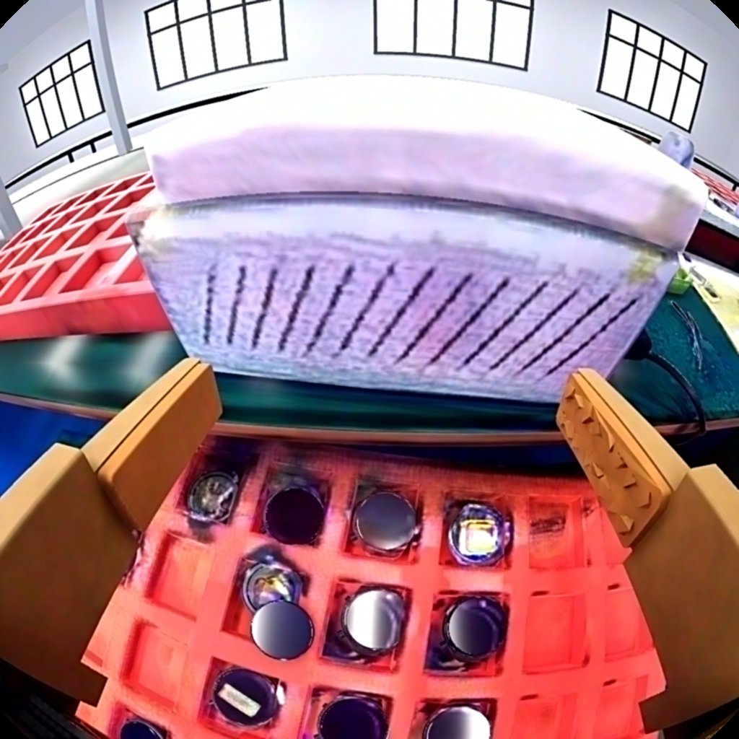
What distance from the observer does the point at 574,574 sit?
0.644ft

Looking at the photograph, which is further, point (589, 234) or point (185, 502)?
point (185, 502)

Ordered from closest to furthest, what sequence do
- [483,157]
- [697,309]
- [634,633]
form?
1. [483,157]
2. [634,633]
3. [697,309]

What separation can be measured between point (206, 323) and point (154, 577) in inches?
8.33

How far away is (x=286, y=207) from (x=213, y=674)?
28.9 cm

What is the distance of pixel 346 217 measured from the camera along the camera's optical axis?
4.23 inches

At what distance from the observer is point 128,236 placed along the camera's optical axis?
24.3cm

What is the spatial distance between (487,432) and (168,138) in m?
0.186

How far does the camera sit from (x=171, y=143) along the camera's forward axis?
87mm

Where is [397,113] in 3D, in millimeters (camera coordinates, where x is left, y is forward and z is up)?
(-8, 78, 71)

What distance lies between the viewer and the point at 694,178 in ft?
0.223

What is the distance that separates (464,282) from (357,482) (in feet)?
0.635

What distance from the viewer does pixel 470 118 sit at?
76mm

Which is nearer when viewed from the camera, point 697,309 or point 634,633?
point 634,633

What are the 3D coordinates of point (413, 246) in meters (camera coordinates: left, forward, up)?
(-0.015, 0.113, 0.042)

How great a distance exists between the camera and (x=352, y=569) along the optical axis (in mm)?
212

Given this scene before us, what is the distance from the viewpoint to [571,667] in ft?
0.494
